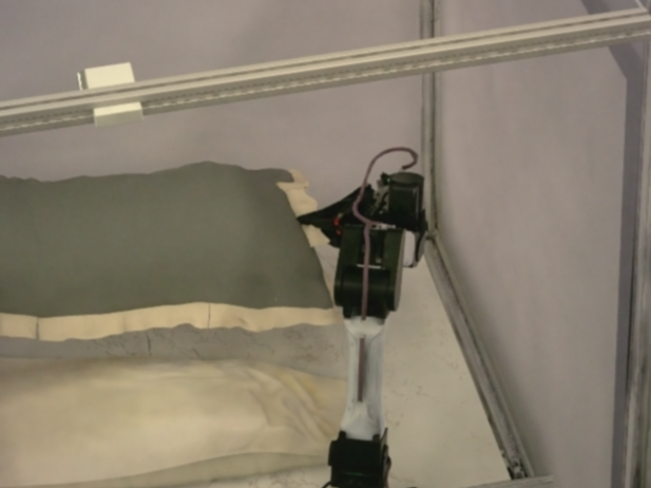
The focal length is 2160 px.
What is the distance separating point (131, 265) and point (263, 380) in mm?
297

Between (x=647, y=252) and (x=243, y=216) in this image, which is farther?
(x=243, y=216)

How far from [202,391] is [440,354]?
442mm

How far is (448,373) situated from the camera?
360.4 centimetres

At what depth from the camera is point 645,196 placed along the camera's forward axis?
273.4cm

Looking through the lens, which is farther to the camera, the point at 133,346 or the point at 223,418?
the point at 133,346

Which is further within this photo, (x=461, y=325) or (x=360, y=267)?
(x=461, y=325)

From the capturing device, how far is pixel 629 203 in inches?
115.13

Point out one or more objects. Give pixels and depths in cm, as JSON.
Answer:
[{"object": "grey pillowcase", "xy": [79, 267], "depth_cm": 341.8}]

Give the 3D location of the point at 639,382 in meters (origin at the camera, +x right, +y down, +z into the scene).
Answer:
(0.422, 0.186, 2.890)

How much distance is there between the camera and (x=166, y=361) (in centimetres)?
357.7

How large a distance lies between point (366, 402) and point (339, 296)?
169 millimetres

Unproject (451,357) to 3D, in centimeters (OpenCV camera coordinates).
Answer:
(21.2, 19.1, 363.7)

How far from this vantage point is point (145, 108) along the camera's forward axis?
2.494 m

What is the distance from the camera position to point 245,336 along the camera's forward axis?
12.166 feet

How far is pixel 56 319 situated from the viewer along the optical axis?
11.232ft

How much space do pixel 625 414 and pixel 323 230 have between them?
2.423ft

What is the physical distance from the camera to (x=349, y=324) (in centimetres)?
317.5
